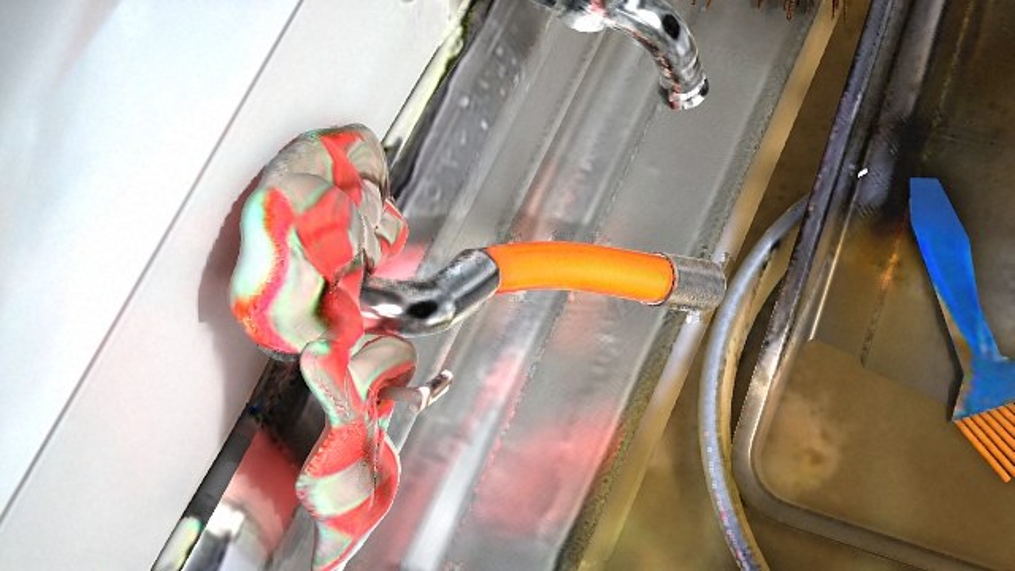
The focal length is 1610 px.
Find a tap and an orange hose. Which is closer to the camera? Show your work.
Tap: at (428, 297), depth: about 58.4 cm
Orange hose: at (559, 273), depth: about 65.1 cm
Depths: 58.4 < 65.1
Answer: tap
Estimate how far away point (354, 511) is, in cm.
61.3
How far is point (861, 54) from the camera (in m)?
0.89
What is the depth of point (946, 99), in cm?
91.6
